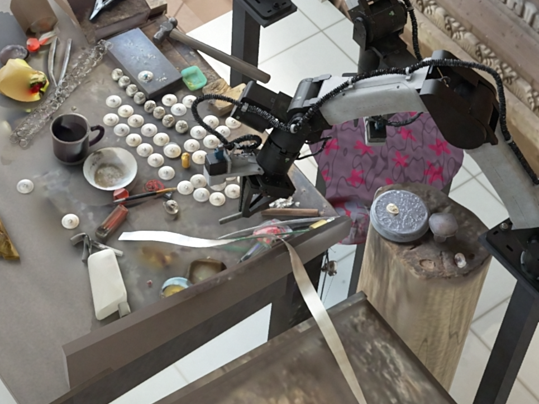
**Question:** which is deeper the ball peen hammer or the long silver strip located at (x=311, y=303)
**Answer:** ball peen hammer

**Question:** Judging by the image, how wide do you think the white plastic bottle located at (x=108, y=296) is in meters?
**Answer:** 0.05

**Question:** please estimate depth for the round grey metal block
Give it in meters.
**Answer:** 2.43

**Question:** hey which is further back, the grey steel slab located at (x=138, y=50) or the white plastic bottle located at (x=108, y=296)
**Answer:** grey steel slab

